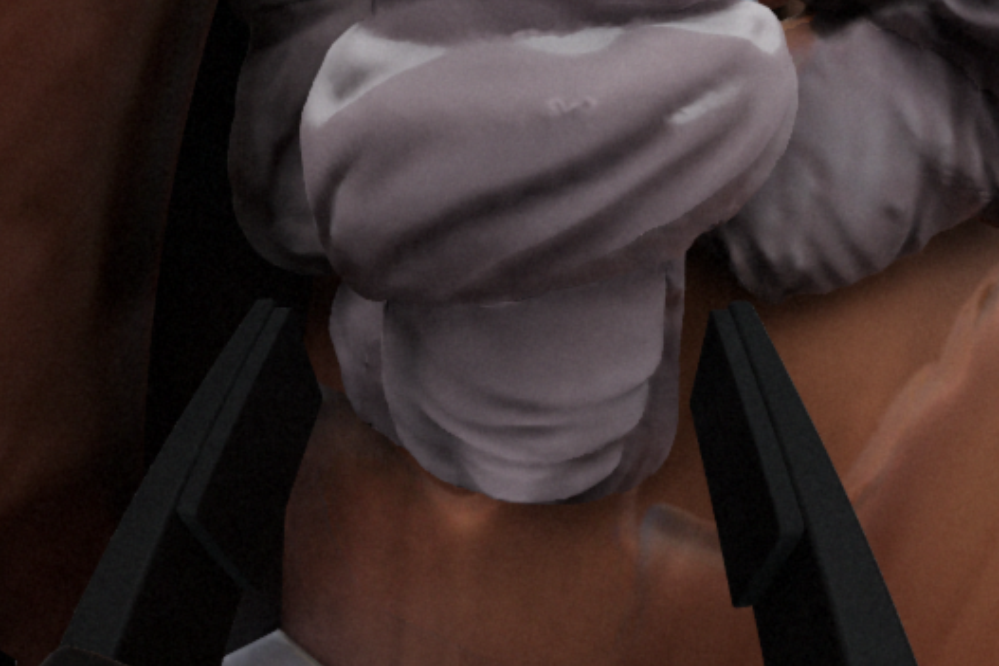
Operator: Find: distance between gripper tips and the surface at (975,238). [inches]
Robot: The surface at (975,238) is 3.7 in away.
